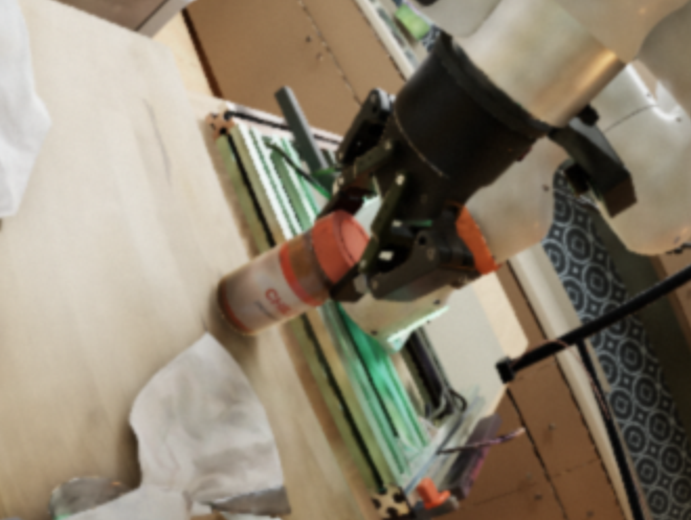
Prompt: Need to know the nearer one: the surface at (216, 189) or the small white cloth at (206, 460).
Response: the small white cloth at (206, 460)

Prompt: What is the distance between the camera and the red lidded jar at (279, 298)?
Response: 34.8 centimeters

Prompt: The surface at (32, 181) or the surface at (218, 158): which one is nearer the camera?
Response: the surface at (32, 181)

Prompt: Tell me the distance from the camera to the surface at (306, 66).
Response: 212.9 centimeters

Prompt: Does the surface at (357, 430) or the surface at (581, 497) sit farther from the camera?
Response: the surface at (581, 497)

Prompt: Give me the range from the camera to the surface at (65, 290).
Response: 26.6 centimeters

